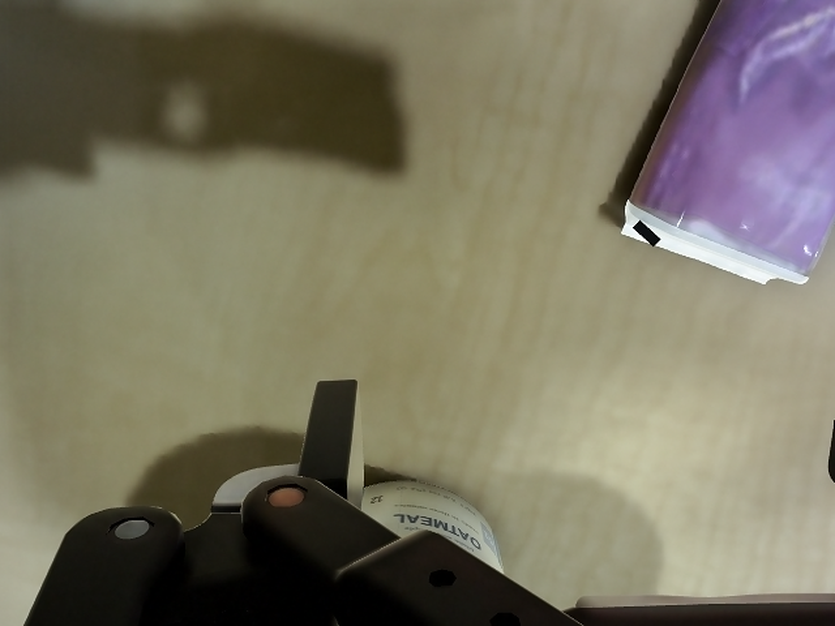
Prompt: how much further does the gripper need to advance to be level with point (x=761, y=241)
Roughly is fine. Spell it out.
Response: ten centimetres

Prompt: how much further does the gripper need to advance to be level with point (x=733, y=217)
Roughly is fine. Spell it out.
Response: ten centimetres

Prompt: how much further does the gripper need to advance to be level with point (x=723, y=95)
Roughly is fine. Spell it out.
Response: eleven centimetres

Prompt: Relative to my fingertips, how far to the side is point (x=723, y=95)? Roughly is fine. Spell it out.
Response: right six centimetres

